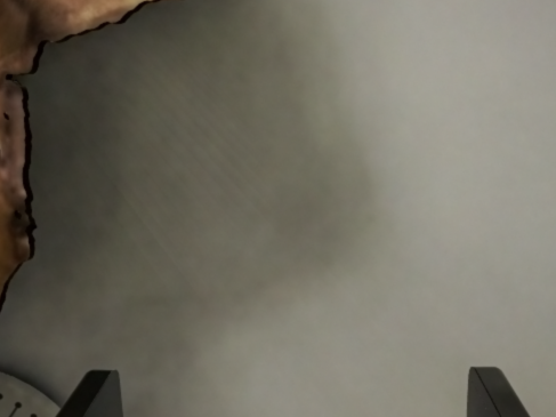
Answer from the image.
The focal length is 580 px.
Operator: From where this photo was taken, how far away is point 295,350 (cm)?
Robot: 23.3cm
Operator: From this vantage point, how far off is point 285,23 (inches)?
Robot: 8.2in
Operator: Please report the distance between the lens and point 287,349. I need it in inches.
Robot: 9.2in
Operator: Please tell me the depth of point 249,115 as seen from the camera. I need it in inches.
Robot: 8.5in
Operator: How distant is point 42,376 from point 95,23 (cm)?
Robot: 15.0cm
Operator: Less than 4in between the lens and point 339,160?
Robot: no
